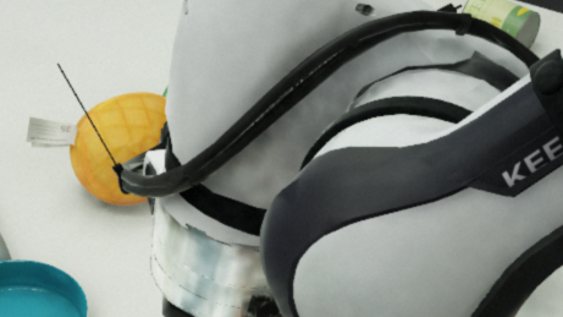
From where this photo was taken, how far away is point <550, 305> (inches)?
45.6 inches

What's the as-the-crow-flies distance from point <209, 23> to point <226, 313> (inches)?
5.6 inches

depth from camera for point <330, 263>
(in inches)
21.9 inches

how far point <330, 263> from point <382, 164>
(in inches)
1.6 inches

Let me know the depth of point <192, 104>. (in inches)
25.7 inches

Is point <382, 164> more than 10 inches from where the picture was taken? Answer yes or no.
yes

